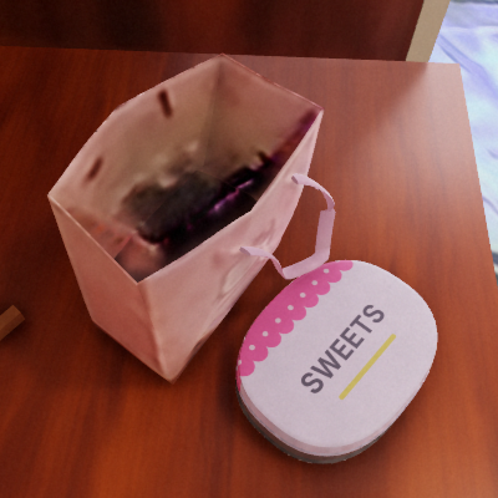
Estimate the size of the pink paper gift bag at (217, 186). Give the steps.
True size ≈ 15.0 cm
Edges: (82, 295), (319, 105)
Size in pixels = √((319 − 82)² + (295 − 105)²) = 304 px
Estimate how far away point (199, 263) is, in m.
0.24
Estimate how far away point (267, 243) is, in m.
0.31
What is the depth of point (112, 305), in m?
0.28
